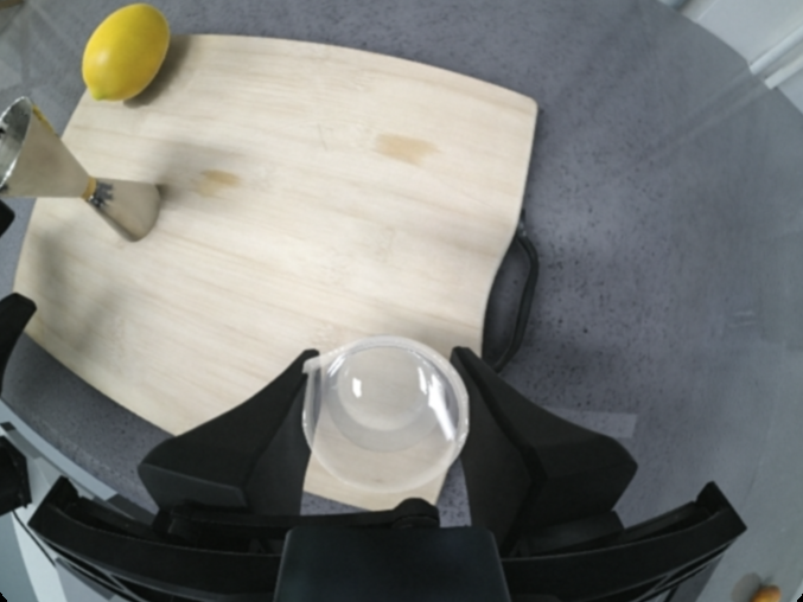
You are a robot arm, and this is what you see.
- With depth held fixed, what translation aligns the gripper with the silver metal jigger?
- left by 14.8 cm, up by 8.6 cm
- With depth held fixed, what translation aligns the gripper with the yellow lemon?
- left by 16.8 cm, up by 16.7 cm
- How far does the TCP still need to travel forward to reach the level of the yellow lemon?
- 9.9 cm
